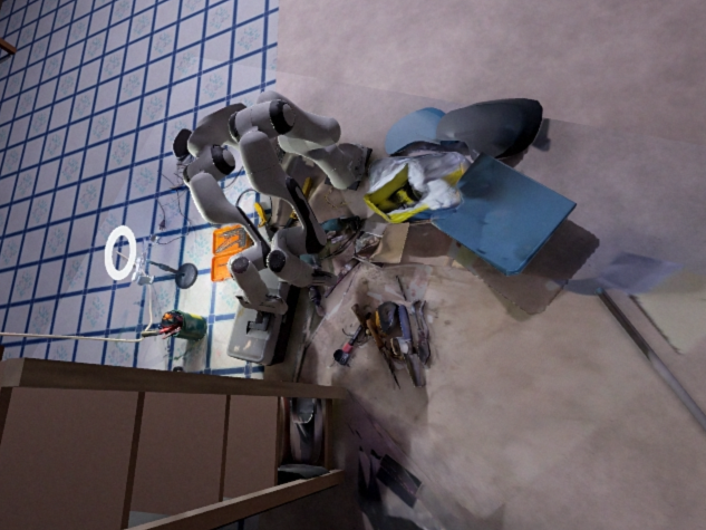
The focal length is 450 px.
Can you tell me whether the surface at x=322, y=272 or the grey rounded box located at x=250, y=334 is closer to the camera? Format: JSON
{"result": "surface at x=322, y=272"}
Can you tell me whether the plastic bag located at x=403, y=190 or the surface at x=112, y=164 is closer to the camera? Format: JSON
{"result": "plastic bag located at x=403, y=190"}
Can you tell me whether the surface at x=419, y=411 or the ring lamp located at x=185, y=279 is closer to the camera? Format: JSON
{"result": "surface at x=419, y=411"}
